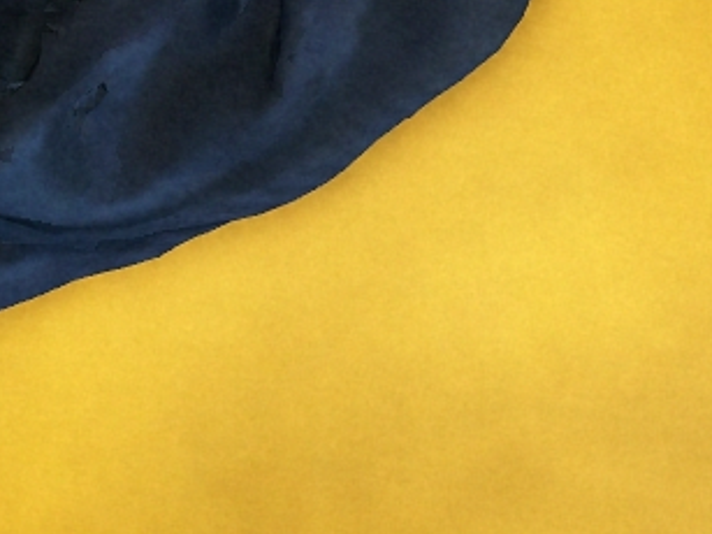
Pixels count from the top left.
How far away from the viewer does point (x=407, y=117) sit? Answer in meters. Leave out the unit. 0.338
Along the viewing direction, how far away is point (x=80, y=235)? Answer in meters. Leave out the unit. 0.354
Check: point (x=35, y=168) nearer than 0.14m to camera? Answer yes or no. no
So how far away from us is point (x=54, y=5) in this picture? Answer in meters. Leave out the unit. 0.332
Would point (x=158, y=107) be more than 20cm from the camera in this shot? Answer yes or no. yes
